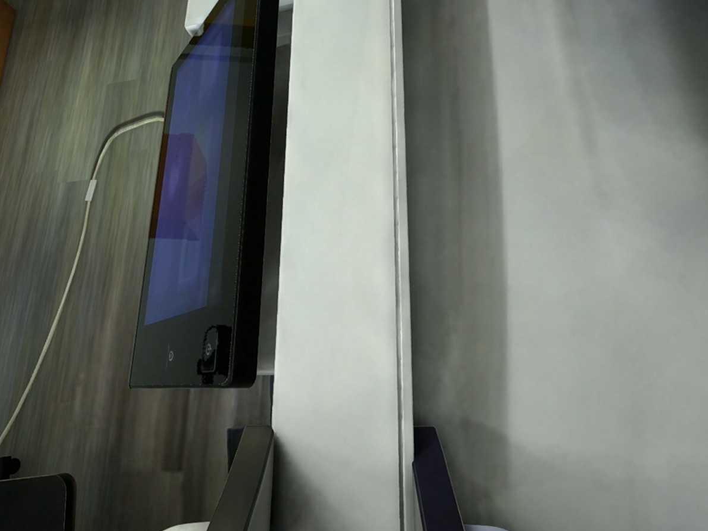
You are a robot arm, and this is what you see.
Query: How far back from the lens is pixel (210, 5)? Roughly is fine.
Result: around 36 centimeters
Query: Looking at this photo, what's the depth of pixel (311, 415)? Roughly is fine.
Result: around 10 centimeters
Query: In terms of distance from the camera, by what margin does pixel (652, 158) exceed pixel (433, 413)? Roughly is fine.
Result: around 3 centimeters
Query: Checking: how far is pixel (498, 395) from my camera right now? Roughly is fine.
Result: around 12 centimeters
